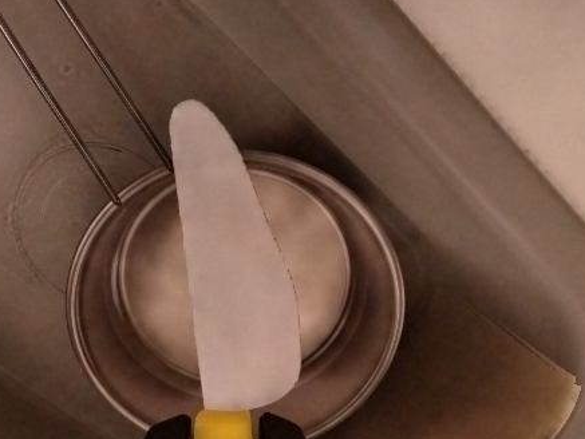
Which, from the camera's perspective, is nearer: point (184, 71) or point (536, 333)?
point (536, 333)

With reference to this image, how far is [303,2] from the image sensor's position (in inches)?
3.21

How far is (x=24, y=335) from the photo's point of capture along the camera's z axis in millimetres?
161

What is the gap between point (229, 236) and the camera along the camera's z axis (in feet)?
0.359

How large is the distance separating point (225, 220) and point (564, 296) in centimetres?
7.2

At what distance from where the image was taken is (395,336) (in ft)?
0.470

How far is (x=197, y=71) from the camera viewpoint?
0.145 meters

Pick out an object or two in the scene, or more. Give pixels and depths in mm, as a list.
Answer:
- toy knife (236, 252): 110 mm
- silver pot (127, 252): 156 mm

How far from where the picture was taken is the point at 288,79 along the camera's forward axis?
0.124m

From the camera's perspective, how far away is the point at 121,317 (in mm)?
160

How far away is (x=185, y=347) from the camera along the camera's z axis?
167 millimetres

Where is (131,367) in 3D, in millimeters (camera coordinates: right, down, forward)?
(-55, 51, 155)

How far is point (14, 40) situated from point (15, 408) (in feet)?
0.413

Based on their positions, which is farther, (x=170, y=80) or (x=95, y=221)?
(x=170, y=80)

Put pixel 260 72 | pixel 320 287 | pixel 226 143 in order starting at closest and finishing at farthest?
pixel 226 143
pixel 260 72
pixel 320 287

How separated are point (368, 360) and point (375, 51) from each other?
0.098 meters

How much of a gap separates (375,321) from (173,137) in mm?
88

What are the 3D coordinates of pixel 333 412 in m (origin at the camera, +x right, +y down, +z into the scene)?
(0.013, 0.062, 0.150)
